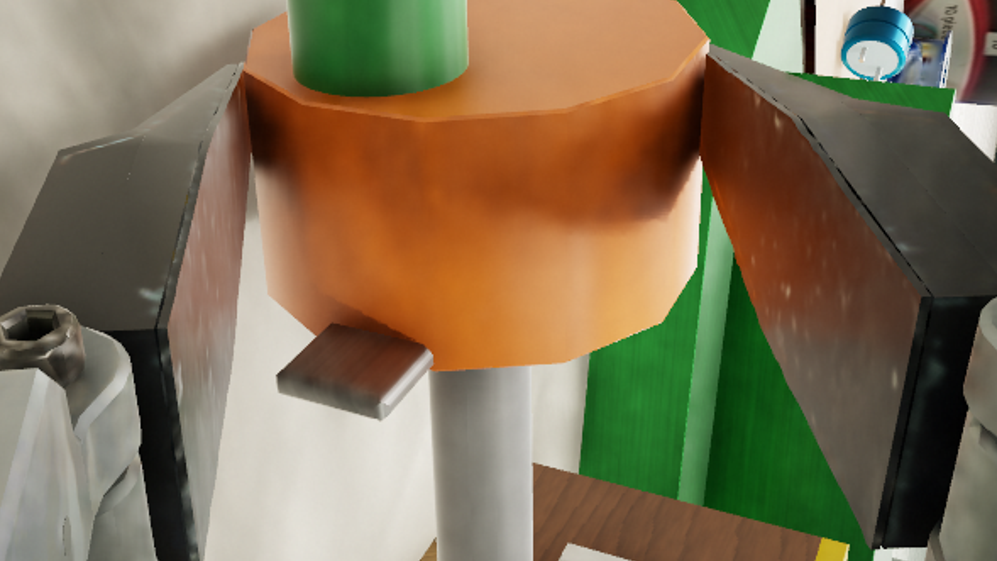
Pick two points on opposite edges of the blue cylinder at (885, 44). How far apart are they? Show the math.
Physical size ≈ 2.6 cm
Opposite edges: (845, 35), (908, 50)
Apparent size = √((908 − 845)² + (50 − 35)²) = 65 px
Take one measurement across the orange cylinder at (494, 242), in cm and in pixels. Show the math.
Physical size ≈ 4.5 cm
Opposite edges: (260, 230), (697, 253)
Apparent size = √((697 − 260)² + (253 − 230)²) = 438 px
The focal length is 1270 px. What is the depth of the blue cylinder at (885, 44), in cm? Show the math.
Depth = focal length × physical size ÷ apparent size = 1270 × 2.6 ÷ 65 = 50.8 cm
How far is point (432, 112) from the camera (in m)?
0.11
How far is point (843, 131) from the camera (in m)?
0.10
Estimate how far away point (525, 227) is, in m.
0.11
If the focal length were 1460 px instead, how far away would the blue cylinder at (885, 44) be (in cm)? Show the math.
Depth = focal length × physical size ÷ apparent size = 1460 × 2.6 ÷ 65 = 58.4 cm
